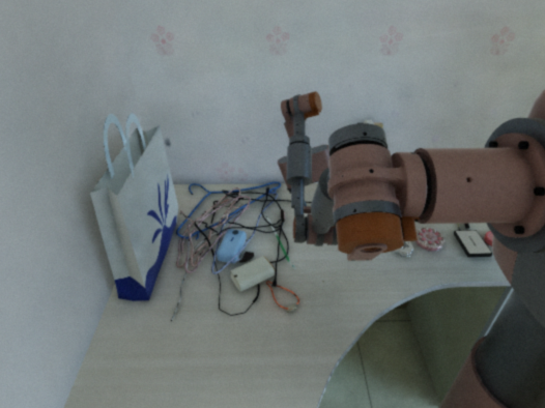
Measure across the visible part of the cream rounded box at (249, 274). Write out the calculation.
Real size: about 10.9 cm
Endpoints: (234, 281), (271, 264)
Size in pixels = sqrt((271 - 234)^2 + (281 - 264)^2) = 41 px
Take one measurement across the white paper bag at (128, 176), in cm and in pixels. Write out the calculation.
Real size: about 45.1 cm
Endpoints: (114, 115), (154, 286)
Size in pixels = sqrt((154 - 114)^2 + (286 - 115)^2) = 176 px
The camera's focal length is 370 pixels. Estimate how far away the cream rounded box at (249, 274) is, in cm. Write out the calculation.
Distance from the camera = focal length * real size / size in pixels = 370 * 10.9 / 41 = 98.4 cm
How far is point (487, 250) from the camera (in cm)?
107.7
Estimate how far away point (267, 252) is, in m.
1.082
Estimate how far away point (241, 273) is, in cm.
97.3
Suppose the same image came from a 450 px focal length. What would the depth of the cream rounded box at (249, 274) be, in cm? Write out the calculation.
Distance from the camera = focal length * real size / size in pixels = 450 * 10.9 / 41 = 119.6 cm
